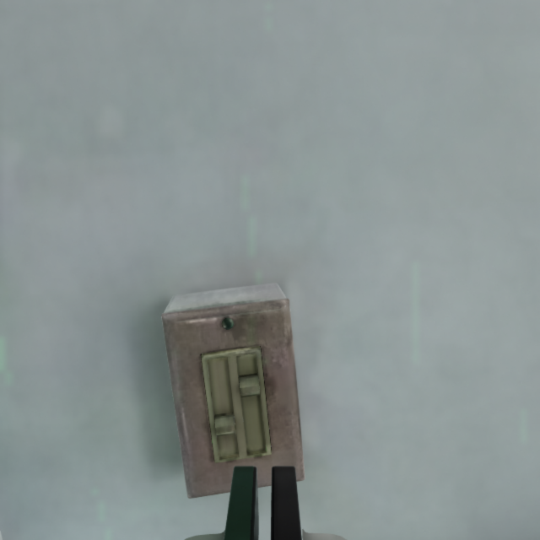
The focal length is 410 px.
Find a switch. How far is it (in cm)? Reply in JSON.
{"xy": [209, 326], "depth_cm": 22.5}
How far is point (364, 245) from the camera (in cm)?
27.8
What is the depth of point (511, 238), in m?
0.291
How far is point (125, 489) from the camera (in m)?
0.285
